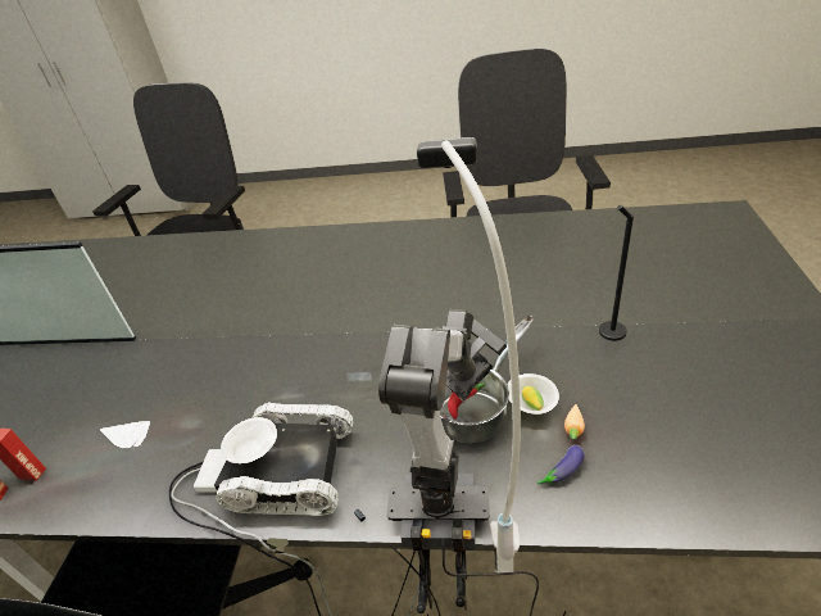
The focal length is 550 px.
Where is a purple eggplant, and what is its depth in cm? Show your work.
Location: (574, 453)
Opposite edges: (550, 483), (582, 448)
Size in pixels = √((582 − 550)² + (483 − 448)²) = 47 px
True size ≈ 10.2 cm
Depth = focal length × true size / size in pixels = 550 × 10.2 / 47 = 119.4 cm
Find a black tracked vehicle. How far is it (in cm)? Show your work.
Location: (272, 481)
Opposite edges: (280, 514), (286, 404)
Size in pixels = √((286 − 280)² + (514 − 404)²) = 110 px
True size ≈ 23.8 cm
Depth = focal length × true size / size in pixels = 550 × 23.8 / 110 = 119.0 cm
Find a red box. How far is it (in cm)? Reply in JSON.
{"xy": [10, 454], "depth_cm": 123.1}
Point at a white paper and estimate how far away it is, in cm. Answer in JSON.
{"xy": [123, 440], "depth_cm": 135.7}
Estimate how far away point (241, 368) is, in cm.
151.3
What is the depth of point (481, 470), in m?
1.18
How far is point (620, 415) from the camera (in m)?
1.25
